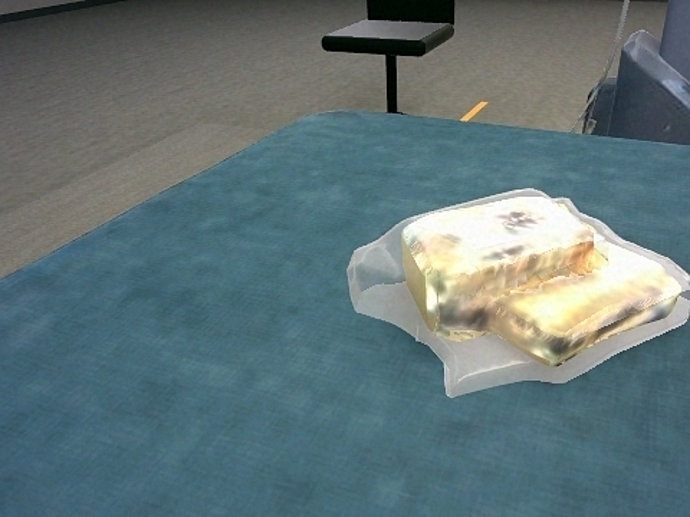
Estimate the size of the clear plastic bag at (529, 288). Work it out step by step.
Physical size ≈ 12.9 cm
Edge pixels: (392, 324), (659, 254)
Apparent size = √((659 − 392)² + (324 − 254)²) = 276 px
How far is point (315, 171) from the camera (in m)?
0.448
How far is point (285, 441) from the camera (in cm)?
22.2
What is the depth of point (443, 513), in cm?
19.5
